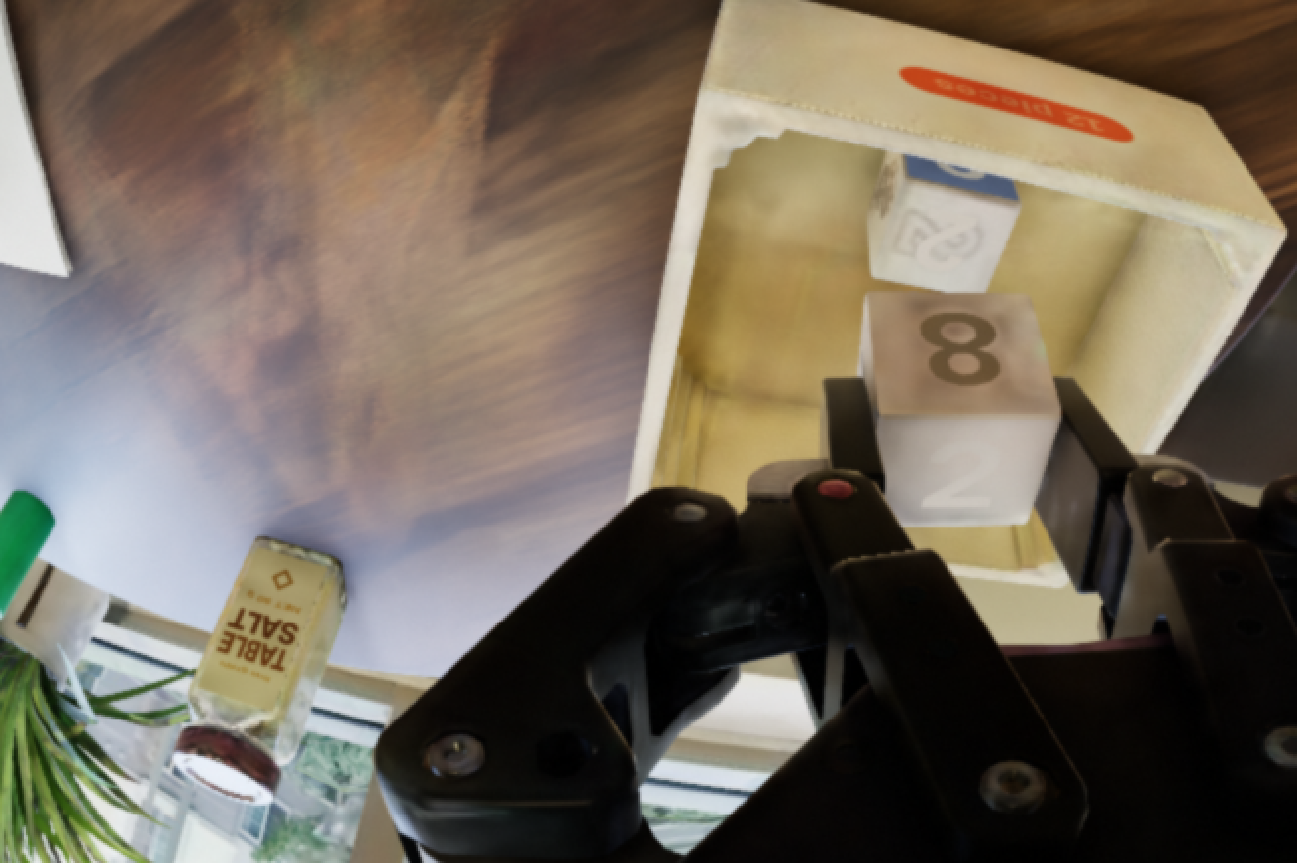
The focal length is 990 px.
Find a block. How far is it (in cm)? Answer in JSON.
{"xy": [963, 400], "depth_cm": 15.0}
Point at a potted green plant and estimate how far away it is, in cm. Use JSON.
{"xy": [16, 666], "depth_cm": 62.3}
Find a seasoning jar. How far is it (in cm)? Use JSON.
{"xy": [266, 660], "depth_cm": 33.0}
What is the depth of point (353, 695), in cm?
79.2
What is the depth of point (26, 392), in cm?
33.0
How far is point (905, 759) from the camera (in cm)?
8.0
